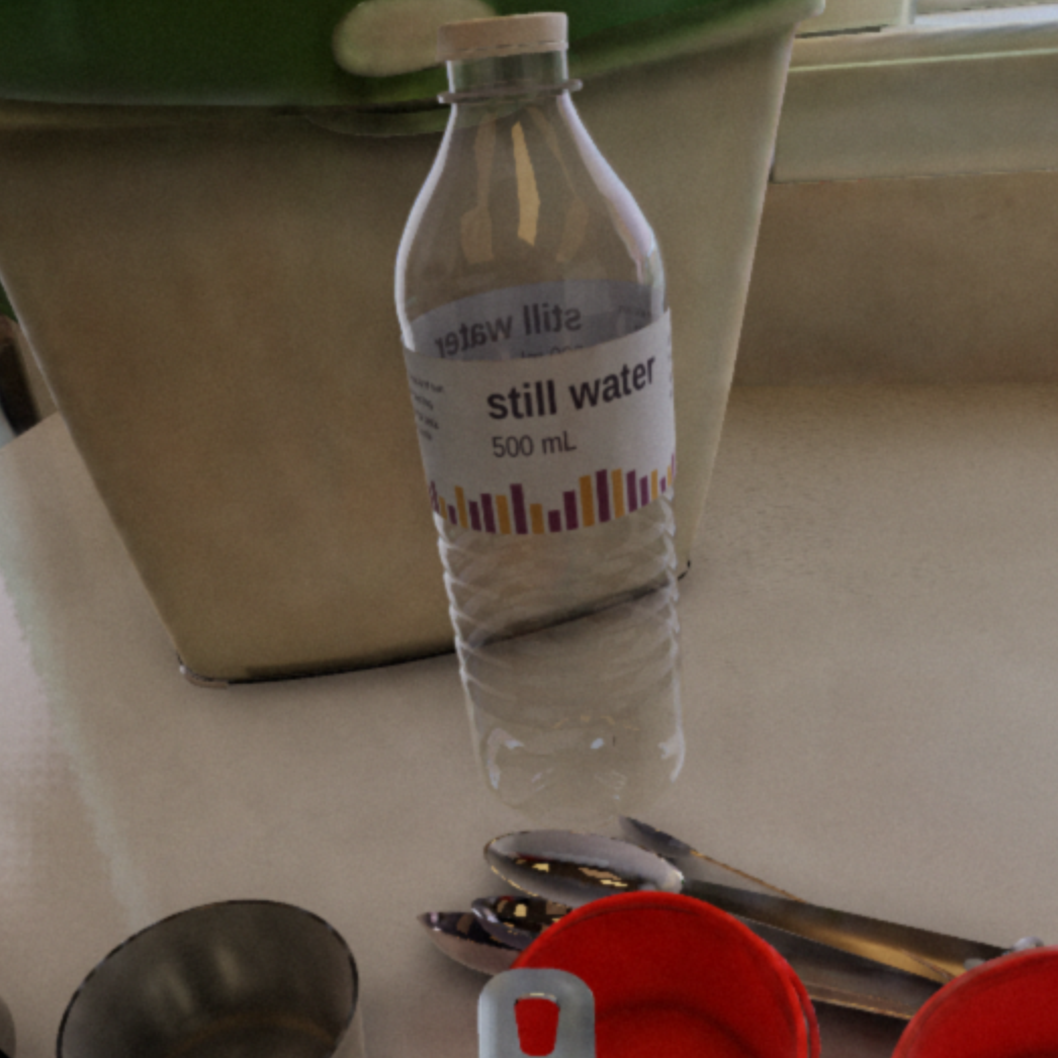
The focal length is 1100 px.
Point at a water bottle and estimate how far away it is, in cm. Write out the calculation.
Position in the image: (543, 545)
Endpoints: (419, 446), (675, 436)
Apparent size = sqrt((675 - 419)^2 + (446 - 436)^2) = 256 px
Actual size ≈ 6.1 cm
Depth = focal length * actual size / apparent size = 1100 * 6.1 / 256 = 26.2 cm
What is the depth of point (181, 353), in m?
0.32
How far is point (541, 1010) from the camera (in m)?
0.24
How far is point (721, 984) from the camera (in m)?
0.24
